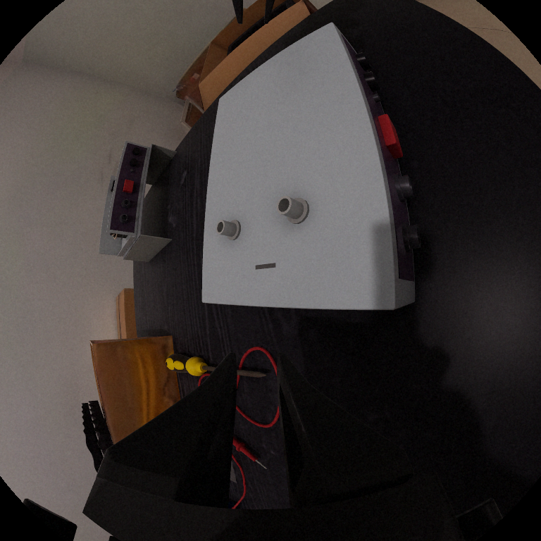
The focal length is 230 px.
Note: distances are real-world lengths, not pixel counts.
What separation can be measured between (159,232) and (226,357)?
16.32 inches

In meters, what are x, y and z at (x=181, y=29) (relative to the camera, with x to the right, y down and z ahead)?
(-0.542, -1.467, 0.799)

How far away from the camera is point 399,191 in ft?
0.339

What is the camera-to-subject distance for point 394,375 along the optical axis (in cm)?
12.9

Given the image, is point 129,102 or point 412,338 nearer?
point 412,338

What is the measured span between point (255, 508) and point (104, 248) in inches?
21.21

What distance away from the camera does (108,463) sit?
0.088 feet

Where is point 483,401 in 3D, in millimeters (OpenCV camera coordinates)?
(129, 80, 83)

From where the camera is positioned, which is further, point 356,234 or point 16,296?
point 16,296

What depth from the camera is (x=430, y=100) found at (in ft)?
0.370

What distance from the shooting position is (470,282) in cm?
10.2

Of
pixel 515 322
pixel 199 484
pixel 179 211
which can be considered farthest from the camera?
pixel 179 211

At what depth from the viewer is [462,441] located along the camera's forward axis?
8.5 cm

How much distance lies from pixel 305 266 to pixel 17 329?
107.3cm

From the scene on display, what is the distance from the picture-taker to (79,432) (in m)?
0.541

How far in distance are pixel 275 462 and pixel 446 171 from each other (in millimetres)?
297

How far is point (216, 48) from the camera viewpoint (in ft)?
1.563
